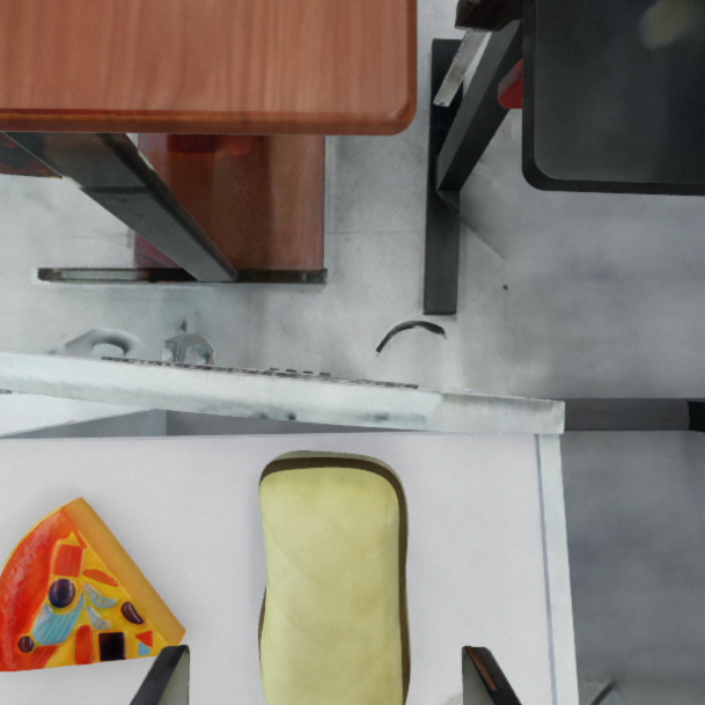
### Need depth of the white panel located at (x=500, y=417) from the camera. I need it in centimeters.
17.0 centimeters

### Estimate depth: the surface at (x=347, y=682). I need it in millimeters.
141 millimeters

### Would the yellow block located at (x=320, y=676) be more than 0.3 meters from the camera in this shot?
nope

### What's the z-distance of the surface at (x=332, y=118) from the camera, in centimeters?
28.6 centimeters

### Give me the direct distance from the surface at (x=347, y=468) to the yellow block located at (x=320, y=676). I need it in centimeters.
6.0 centimeters

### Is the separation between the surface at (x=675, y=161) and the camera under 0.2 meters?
nope

